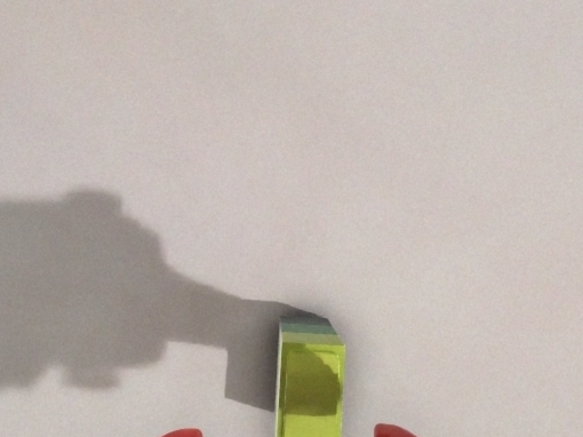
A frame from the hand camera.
Operator: What's farther from the viewpoint: pixel <401, 435> or the green toy brick seen at <314, 365>?
Robot: green toy brick seen at <314, 365>
Operator: What's the distance from my viewpoint to pixel <304, 365> (centimeters)? Roughly is fine. Leave out the unit.
Robot: 9
Operator: How far off is pixel <322, 352> from whoever took this picture (centimeters)? Roughly is fine. Leave out the unit.
Robot: 9
Operator: Report the point-to-point distance between pixel <322, 352> and pixel <401, 435>. (Unit: centimeters) Roughly is fine. Leave out the unit.
Robot: 3
Operator: What's the camera depth reading for pixel <281, 366> (centimeters)? Roughly is fine. Leave out the unit.
Robot: 9
